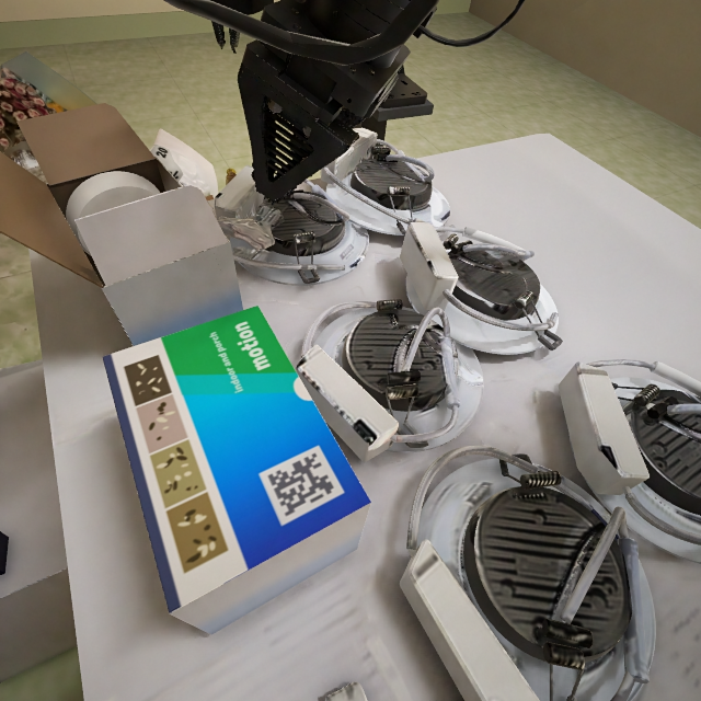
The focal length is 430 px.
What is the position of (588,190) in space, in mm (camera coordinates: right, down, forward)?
(262, -176, 468)

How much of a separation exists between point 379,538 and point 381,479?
33 mm

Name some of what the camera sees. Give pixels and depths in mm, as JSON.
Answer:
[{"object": "open product box", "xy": [135, 256], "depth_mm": 228}]

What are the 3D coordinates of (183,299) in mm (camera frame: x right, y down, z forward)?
(-105, -32, 267)

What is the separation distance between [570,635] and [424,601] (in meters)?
0.062

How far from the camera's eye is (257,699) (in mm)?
184

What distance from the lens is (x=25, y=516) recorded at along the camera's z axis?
48.8 cm

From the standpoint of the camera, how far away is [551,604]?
192 mm

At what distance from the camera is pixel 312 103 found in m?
0.217

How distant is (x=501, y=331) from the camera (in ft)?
0.996

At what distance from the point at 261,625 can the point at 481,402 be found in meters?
0.181

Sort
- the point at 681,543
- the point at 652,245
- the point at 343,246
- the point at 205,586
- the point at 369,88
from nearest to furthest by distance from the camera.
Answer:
the point at 205,586 → the point at 369,88 → the point at 681,543 → the point at 343,246 → the point at 652,245

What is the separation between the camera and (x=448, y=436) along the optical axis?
265 mm

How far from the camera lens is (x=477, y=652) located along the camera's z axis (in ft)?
0.557

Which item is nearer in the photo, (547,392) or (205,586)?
(205,586)

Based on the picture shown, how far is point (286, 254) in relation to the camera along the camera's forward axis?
34.7cm

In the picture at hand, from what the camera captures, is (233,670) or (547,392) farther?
(547,392)

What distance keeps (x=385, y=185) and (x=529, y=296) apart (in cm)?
17.1
